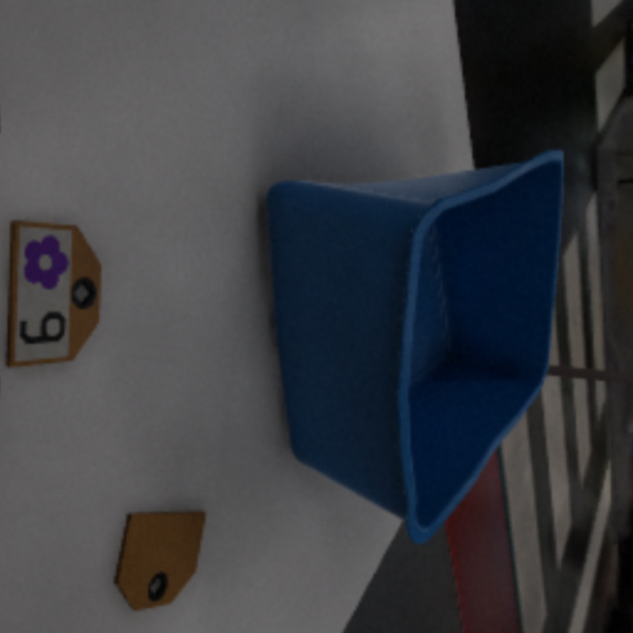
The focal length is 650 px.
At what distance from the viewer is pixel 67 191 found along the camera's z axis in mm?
243

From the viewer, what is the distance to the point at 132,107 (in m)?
0.269

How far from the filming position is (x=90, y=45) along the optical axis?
0.808ft

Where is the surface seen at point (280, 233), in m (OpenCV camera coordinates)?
(-0.022, -0.046, 0.347)

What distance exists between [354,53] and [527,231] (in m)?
0.199

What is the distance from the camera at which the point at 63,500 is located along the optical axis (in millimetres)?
254

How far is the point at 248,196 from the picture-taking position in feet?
1.141

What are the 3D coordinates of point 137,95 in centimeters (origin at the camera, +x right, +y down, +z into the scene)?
(-8.1, -9.9, 27.1)

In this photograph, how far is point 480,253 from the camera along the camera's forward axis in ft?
1.838

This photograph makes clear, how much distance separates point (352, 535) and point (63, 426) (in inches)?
11.18

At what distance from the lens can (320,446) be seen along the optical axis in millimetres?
373

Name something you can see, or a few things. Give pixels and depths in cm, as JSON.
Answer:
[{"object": "brown tag", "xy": [161, 557], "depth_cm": 30.3}, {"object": "purple flower tag", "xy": [65, 320], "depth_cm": 24.3}, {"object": "blue bin", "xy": [429, 354], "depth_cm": 58.1}]

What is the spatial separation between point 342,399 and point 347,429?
0.018 meters

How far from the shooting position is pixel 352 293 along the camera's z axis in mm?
318
